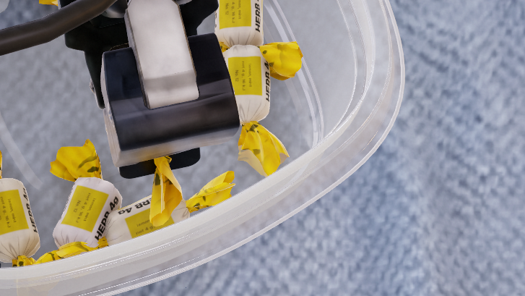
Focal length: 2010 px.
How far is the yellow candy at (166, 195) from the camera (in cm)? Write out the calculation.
Real span ≈ 1.7 cm
Edges: (164, 222), (169, 157)
Span in pixels = √((169 − 164)² + (222 − 157)²) = 65 px
Distance from the camera = focal length × real span ÷ span in pixels = 2010 × 1.7 ÷ 65 = 52.6 cm
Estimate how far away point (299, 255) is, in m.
0.621
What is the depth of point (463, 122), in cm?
64.5
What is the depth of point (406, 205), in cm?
62.4
